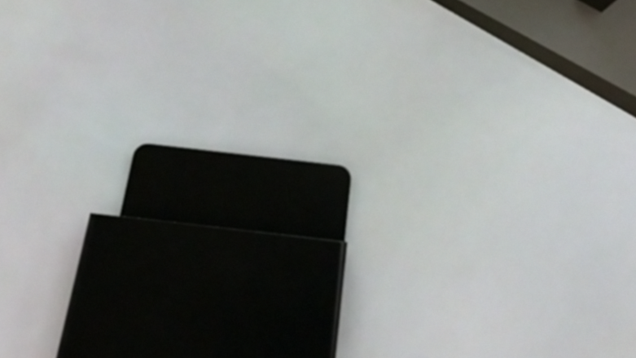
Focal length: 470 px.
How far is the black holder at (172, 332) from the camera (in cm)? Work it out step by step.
Physical span ~ 12.2 cm
Edge pixels: (77, 266), (341, 297)
Span in pixels = sqrt((341 - 77)**2 + (297 - 266)**2) = 266 px
Depth = focal length * physical span / span in pixels = 470 * 12.2 / 266 = 21.6 cm
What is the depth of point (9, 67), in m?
0.282
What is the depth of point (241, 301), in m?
0.216
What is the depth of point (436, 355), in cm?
24.9
